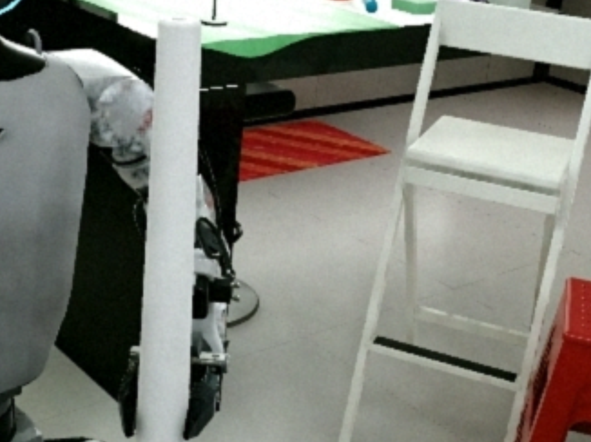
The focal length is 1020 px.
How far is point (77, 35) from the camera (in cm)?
224.4
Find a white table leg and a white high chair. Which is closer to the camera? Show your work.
White table leg: pixel (171, 192), depth ≈ 67.4 cm
White high chair: pixel (475, 171), depth ≈ 208.1 cm
Depths: 67.4 < 208.1
Closer: white table leg
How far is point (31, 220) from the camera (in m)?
0.830
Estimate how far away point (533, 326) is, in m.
2.105
